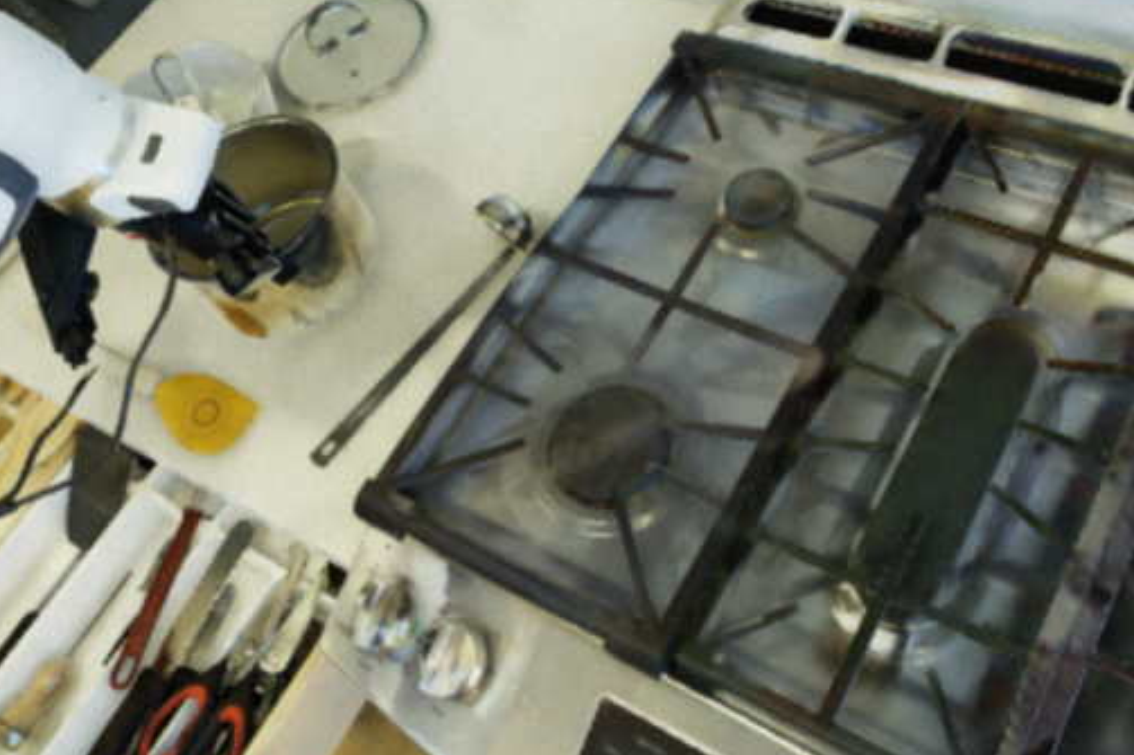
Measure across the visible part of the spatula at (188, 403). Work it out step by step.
Actual span ≈ 5.9 cm
Edge pixels: (169, 432), (208, 374)
Span in pixels = √((208 − 169)² + (432 − 374)²) = 70 px
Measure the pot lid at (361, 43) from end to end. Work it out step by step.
Actual span ≈ 17.3 cm
Edge pixels: (277, 86), (425, 12)
Span in pixels = √((425 − 277)² + (86 − 12)²) = 165 px
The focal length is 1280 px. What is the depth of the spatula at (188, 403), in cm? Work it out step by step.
Distance from the camera = focal length × actual span / span in pixels = 1280 × 5.9 / 70 = 107.9 cm
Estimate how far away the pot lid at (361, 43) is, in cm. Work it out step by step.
Distance from the camera = focal length × actual span / span in pixels = 1280 × 17.3 / 165 = 134.2 cm
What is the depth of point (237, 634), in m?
1.118
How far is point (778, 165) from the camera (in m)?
1.118
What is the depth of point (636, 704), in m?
0.861
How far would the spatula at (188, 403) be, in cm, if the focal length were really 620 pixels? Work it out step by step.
Distance from the camera = focal length × actual span / span in pixels = 620 × 5.9 / 70 = 52.3 cm
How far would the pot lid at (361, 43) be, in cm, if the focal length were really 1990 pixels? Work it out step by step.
Distance from the camera = focal length × actual span / span in pixels = 1990 × 17.3 / 165 = 208.6 cm
